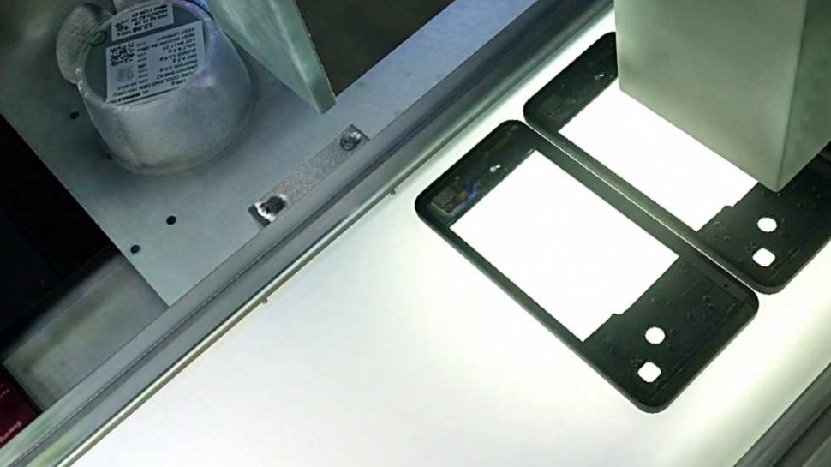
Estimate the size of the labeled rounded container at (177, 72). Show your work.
Physical size ~ 12.5 cm
Edge pixels: (128, 8), (205, 163)
Size in the image = sqrt((205 - 128)**2 + (163 - 8)**2) = 173 px
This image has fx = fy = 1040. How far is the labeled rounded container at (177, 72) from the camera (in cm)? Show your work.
Distance = focal length * physical size / size in the image = 1040 * 12.5 / 173 = 75.1 cm
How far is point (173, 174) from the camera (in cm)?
73.3
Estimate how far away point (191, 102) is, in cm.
69.9
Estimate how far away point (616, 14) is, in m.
0.44
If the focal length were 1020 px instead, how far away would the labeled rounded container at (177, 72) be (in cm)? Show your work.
Distance = focal length * physical size / size in the image = 1020 * 12.5 / 173 = 73.7 cm
